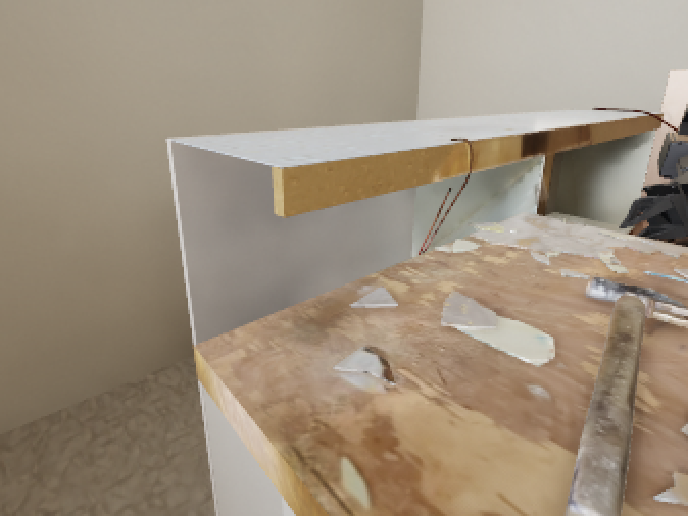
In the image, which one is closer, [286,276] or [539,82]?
[286,276]

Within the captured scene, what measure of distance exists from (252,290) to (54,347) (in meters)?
1.17

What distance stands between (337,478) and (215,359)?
0.15 m

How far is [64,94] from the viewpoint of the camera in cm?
126.6

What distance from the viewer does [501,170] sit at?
2.765ft

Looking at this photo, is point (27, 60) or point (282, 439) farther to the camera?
point (27, 60)

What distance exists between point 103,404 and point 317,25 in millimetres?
1853

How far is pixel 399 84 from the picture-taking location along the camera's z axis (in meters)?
2.24

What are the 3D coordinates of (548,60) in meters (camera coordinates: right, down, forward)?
(0.943, -0.922, 1.786)

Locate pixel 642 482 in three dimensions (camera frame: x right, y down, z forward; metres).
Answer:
(0.173, 0.128, 0.250)

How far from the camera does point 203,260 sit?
700 millimetres

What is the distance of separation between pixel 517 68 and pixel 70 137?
1.94 metres

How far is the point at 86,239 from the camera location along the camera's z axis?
1454 mm

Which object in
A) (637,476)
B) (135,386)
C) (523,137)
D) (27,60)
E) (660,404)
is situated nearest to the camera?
(637,476)

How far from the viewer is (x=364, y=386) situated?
1.056ft

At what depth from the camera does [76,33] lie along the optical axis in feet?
4.04

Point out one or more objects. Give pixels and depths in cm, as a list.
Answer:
- wide cream shard (527,337): 37.8 cm
- wooden handled hammer (586,490): 22.2 cm

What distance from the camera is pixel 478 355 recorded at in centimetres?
35.7
